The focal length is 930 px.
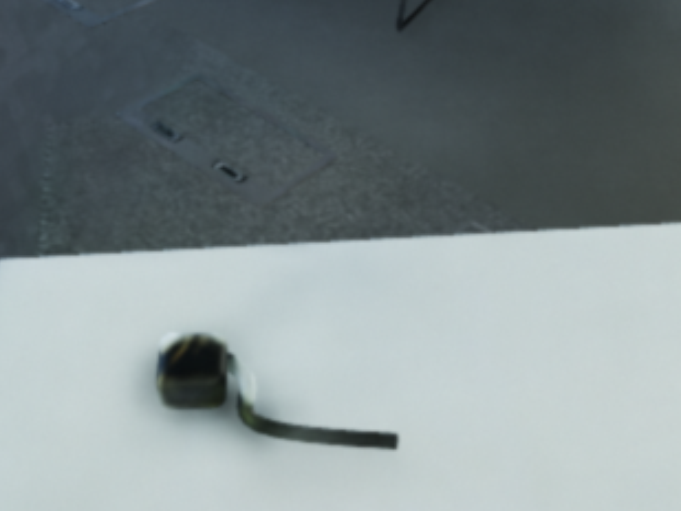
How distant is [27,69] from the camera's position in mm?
1710

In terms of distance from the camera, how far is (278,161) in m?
1.59

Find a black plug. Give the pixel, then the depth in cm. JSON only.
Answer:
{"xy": [195, 373], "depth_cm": 27.5}

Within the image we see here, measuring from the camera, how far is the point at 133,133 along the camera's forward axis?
1.60m

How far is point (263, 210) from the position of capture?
149.3 centimetres

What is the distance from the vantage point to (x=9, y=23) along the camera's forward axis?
1816 mm

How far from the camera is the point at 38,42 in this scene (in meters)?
1.78

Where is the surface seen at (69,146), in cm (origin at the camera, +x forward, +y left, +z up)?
(156.2, 44.9, 18.2)

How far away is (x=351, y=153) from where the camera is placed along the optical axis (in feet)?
5.33

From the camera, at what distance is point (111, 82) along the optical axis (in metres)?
1.71
